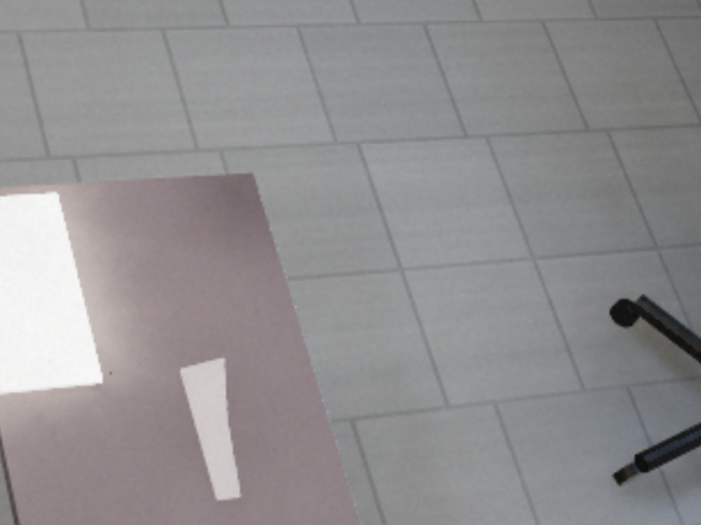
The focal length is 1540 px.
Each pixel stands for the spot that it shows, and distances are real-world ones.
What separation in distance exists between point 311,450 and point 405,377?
1030 millimetres

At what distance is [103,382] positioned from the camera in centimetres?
187.9

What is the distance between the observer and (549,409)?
3.033 metres

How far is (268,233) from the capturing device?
2.086m

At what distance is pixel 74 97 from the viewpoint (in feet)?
9.918

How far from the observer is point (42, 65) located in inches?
119.54

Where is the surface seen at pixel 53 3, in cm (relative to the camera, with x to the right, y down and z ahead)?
(-60.3, -52.7, 312.8)

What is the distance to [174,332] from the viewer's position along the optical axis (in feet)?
6.408

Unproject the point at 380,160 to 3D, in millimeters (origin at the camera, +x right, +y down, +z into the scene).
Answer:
(59, -208, 3213)

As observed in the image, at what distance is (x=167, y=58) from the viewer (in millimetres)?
3158

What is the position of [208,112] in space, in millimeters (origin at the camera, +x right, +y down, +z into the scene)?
(-286, -301, 3121)

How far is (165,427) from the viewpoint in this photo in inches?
73.89

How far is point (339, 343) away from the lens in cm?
294.0
